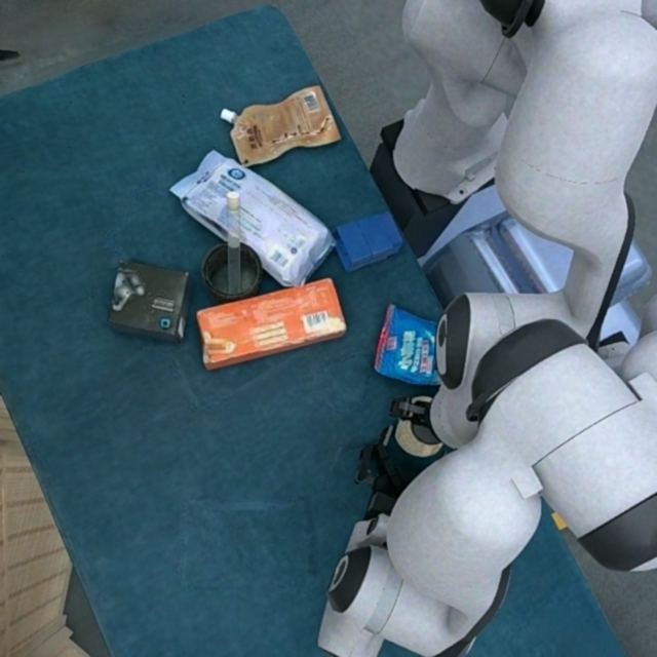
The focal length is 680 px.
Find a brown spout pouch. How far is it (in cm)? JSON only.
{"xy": [299, 115], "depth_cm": 118.5}
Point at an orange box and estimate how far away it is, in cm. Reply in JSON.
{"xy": [262, 336], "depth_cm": 106.4}
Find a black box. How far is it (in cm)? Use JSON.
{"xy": [155, 300], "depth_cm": 103.8}
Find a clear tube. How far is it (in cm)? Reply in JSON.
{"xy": [235, 280], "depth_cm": 107.7}
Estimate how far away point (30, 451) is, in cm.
104.5
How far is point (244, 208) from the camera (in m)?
1.074
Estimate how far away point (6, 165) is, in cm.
113.3
